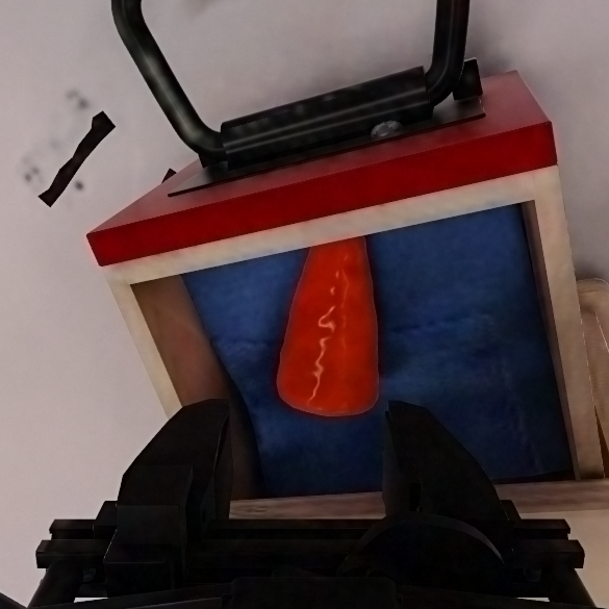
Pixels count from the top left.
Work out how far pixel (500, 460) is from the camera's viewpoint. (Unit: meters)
0.209 m
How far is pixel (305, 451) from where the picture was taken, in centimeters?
22.4 cm
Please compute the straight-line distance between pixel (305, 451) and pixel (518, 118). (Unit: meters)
0.131 m
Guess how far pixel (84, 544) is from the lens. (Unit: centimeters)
12.0 cm
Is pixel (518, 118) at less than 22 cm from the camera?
Yes
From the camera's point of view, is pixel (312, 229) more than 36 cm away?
No
